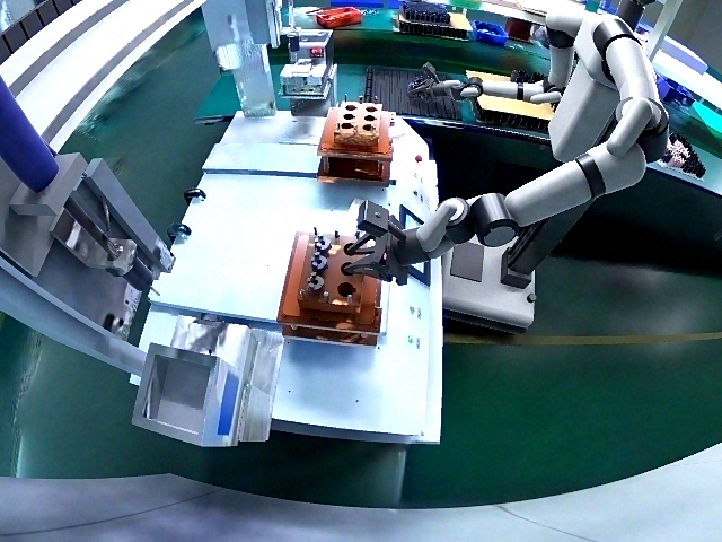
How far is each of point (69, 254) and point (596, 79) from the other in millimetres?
1004

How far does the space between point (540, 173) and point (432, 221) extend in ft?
5.569

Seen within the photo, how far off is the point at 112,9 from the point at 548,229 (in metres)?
1.333

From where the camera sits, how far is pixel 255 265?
844mm

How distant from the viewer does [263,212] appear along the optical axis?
3.028 ft

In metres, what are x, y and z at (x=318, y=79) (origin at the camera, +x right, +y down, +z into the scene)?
(-0.124, -0.560, 0.893)

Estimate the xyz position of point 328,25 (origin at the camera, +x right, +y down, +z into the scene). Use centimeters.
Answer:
(-17.6, -134.5, 154.1)

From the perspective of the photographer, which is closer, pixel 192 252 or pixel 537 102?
pixel 192 252

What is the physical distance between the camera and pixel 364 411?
688 millimetres

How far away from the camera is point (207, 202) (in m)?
0.939

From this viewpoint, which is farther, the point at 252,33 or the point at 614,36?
the point at 252,33

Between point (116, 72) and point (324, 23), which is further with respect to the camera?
point (324, 23)

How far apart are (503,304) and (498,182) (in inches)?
29.06

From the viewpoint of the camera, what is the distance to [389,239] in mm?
525

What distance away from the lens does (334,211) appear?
92.9cm

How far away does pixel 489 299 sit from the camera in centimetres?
143.1

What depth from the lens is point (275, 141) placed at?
3.490ft
